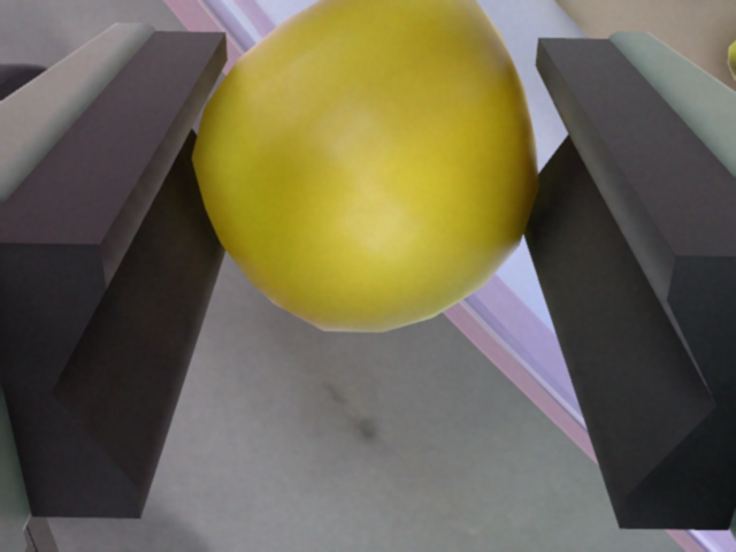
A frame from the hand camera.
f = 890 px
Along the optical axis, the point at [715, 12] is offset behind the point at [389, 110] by 33.1 centimeters.
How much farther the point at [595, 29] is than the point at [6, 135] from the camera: 36.4 centimeters.
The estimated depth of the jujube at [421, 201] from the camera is 8.2 centimeters.
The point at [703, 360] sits 5.4 centimeters from the camera.
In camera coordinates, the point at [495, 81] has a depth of 8.6 centimeters.
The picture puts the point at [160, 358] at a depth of 7.0 centimeters.
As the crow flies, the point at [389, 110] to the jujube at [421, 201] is 0.9 centimeters.
